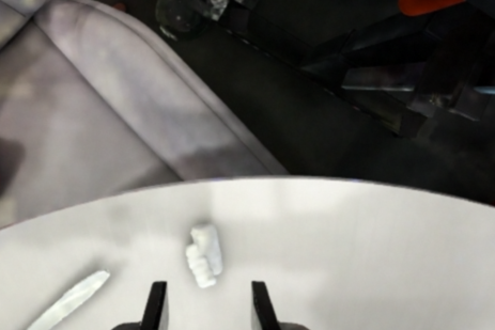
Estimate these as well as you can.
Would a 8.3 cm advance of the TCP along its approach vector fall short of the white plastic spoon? No
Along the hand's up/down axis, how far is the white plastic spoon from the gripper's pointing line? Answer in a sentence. Move 3.1 cm down.
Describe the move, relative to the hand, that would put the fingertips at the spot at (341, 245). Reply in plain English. Approximately 8.1 cm to the right, 0.0 cm up and 5.6 cm forward.
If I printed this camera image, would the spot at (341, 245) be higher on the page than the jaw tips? Yes.
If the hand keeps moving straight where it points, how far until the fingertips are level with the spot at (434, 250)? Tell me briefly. 5.6 cm ahead.
